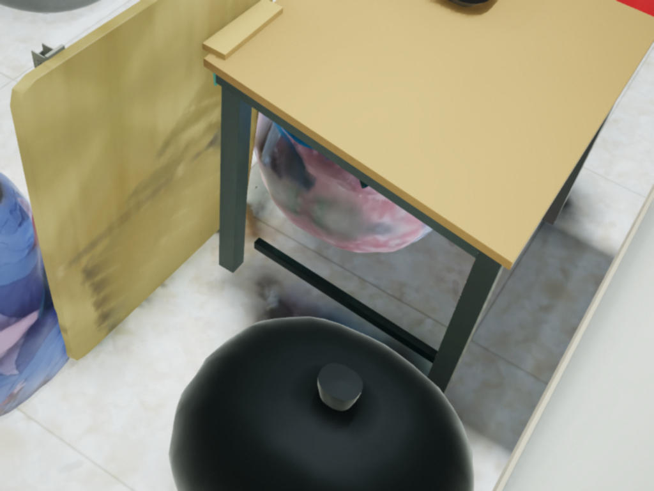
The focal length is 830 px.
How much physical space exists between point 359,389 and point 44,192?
497 mm

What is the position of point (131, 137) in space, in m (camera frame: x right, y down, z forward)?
(-0.289, -0.160, 1.231)

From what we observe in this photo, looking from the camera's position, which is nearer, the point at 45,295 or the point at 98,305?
the point at 45,295

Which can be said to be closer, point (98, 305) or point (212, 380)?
point (212, 380)

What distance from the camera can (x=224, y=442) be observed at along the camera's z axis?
112.9cm

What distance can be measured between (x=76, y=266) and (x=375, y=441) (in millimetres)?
541

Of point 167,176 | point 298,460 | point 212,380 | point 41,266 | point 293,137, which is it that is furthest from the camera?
point 293,137

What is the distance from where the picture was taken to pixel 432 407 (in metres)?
1.174

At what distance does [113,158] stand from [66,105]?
171 mm

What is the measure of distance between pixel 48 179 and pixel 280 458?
1.579 ft

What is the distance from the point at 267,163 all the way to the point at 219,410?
582 millimetres

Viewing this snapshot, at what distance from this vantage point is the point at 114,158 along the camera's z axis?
1.220 metres

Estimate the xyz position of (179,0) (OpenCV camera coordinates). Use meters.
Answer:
(-0.202, -0.337, 1.145)

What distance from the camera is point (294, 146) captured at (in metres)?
1.566

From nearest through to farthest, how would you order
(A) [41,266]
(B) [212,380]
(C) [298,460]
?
(C) [298,460], (B) [212,380], (A) [41,266]

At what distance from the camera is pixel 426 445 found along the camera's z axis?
113.2 centimetres

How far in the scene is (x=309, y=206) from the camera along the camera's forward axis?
1.576 meters

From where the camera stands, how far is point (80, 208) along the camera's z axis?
121.4 cm

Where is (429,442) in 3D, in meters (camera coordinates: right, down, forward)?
(0.140, 0.268, 1.136)

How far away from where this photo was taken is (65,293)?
131.3cm

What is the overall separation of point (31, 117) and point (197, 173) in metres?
0.492

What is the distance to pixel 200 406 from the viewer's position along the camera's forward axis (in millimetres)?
1174

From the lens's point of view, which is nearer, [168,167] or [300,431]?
[300,431]
